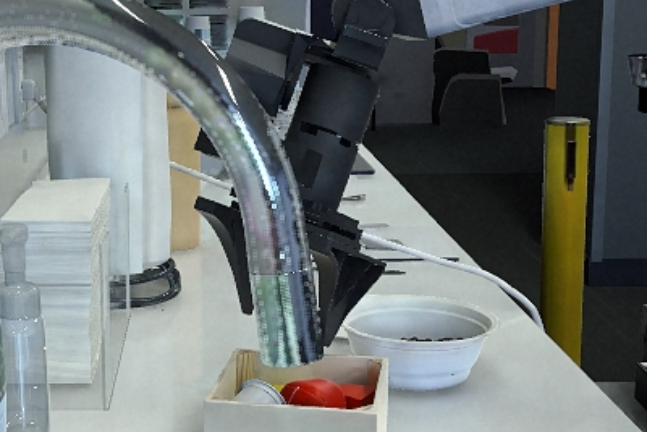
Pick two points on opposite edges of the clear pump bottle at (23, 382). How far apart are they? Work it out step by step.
Actual size ≈ 3.5 cm
Opposite edges: (6, 383), (48, 381)
Size in the image = sqrt((48 - 6)^2 + (383 - 381)^2) = 42 px
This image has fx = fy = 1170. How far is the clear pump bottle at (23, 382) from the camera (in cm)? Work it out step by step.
Distance from the camera = focal length * actual size / size in the image = 1170 * 3.5 / 42 = 97.5 cm
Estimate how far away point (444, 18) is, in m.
0.86
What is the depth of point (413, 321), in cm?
118.0
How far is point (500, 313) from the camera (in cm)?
133.0
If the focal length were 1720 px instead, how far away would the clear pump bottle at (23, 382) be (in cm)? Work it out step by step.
Distance from the camera = focal length * actual size / size in the image = 1720 * 3.5 / 42 = 143.3 cm
